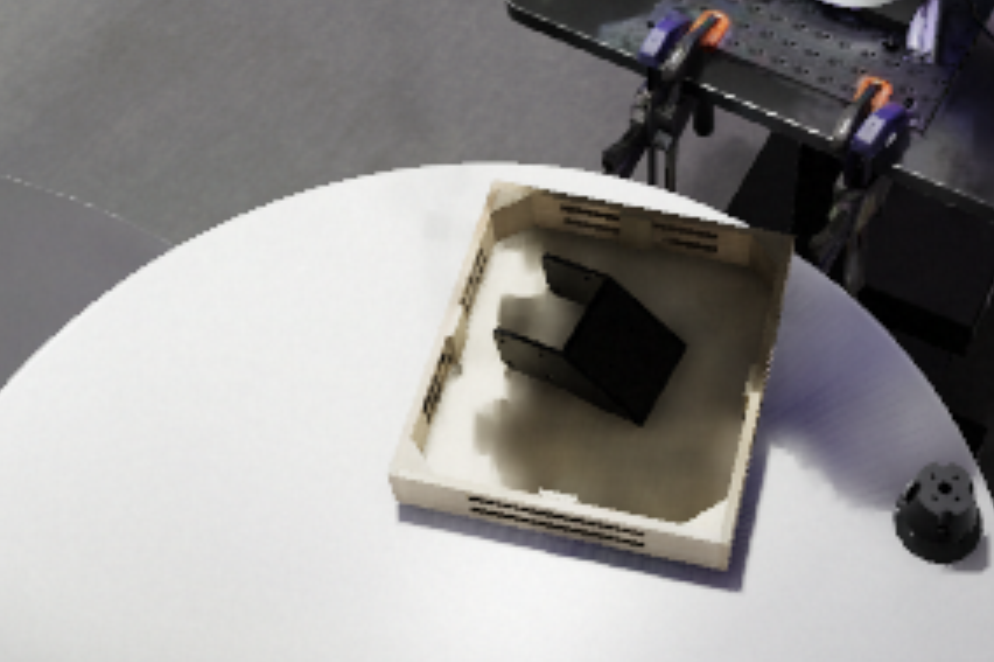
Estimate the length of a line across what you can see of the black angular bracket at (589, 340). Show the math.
Physical size ≈ 10.2 cm
Opposite edges: (567, 391), (615, 283)
Size in the image = √((615 − 567)² + (391 − 283)²) = 118 px
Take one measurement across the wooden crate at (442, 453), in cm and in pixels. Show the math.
Physical size ≈ 30.4 cm
Opposite edges: (555, 535), (625, 203)
Size in the image = √((625 − 555)² + (535 − 203)²) = 339 px
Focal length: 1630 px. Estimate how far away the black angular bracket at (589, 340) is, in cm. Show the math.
Distance from the camera = focal length × physical size ÷ size in the image = 1630 × 10.2 ÷ 118 = 140.9 cm
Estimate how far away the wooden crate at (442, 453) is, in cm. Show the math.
Distance from the camera = focal length × physical size ÷ size in the image = 1630 × 30.4 ÷ 339 = 146.2 cm
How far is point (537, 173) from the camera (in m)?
1.554
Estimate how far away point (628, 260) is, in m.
1.495
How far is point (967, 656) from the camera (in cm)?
128.3
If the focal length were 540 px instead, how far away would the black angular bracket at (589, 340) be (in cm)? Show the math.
Distance from the camera = focal length × physical size ÷ size in the image = 540 × 10.2 ÷ 118 = 46.7 cm
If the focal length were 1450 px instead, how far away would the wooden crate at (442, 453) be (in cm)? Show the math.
Distance from the camera = focal length × physical size ÷ size in the image = 1450 × 30.4 ÷ 339 = 130.0 cm
